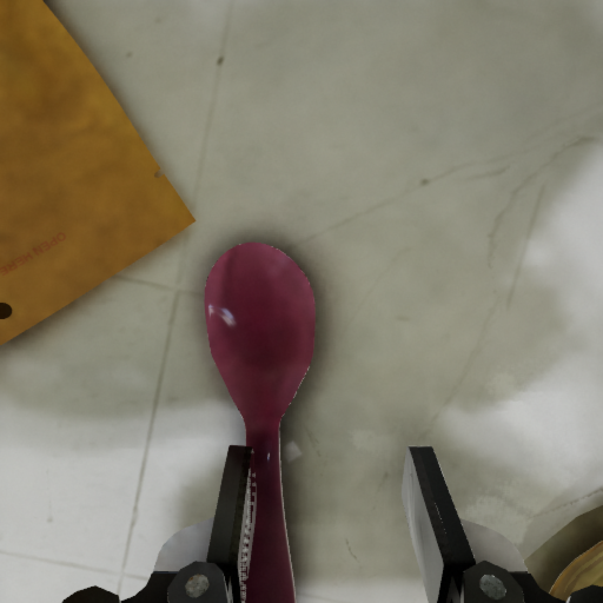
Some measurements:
- the surface at <337, 42> distance from lens (cm): 14.1
- the surface at <279, 292> distance from lens (cm): 14.5
- the surface at <296, 48> distance from lens (cm): 14.1
- the surface at <442, 448> distance from lens (cm): 16.2
